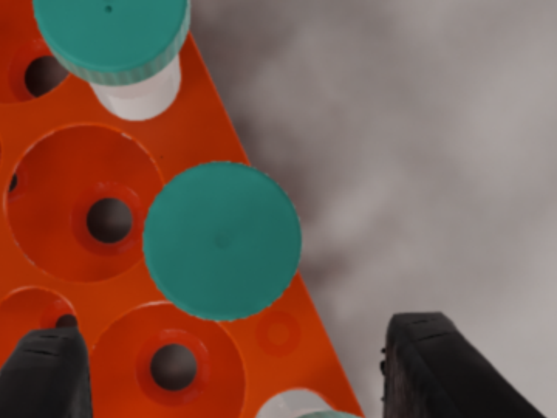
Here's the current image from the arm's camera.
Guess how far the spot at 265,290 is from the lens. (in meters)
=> 0.150m.
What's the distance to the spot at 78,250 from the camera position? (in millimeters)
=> Estimated at 258mm.
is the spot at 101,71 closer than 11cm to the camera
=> No.
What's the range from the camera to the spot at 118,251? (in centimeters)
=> I'd say 25.9cm.
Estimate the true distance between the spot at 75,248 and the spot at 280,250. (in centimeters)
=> Just about 11.7cm.
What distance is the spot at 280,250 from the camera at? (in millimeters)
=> Looks like 151mm.
